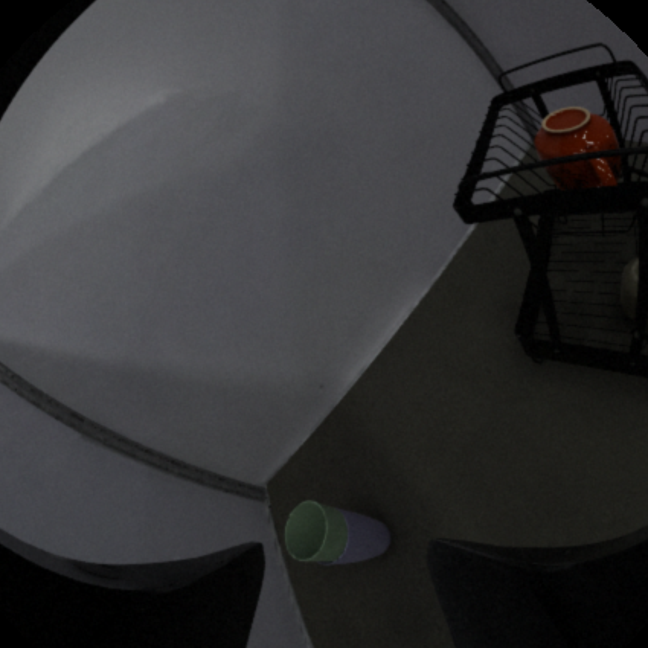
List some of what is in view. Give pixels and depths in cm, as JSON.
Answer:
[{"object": "black dish rack", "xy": [538, 203], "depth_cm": 15.1}, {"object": "light green cup", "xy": [311, 538], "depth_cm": 31.9}, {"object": "purple cup", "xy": [377, 535], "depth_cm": 31.0}]

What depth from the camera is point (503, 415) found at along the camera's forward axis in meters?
0.32

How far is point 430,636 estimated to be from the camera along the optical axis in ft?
0.64

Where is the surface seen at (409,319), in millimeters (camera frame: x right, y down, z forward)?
(170, -10, 569)

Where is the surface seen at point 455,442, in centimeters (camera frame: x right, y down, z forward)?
(18.2, 16.4, 35.6)

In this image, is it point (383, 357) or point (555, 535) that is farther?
point (383, 357)

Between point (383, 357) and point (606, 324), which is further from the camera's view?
point (383, 357)

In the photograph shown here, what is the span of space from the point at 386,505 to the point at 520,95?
0.61 m

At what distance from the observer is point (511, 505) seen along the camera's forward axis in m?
0.25

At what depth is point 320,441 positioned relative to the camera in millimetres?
574

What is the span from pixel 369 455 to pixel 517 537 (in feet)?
0.93

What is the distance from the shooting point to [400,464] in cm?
40.5

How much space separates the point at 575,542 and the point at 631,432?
0.435 feet

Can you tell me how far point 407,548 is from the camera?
0.31 m

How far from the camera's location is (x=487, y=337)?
405 millimetres

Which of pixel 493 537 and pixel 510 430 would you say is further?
pixel 510 430

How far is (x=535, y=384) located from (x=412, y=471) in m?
0.22

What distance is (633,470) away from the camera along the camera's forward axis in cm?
15.2
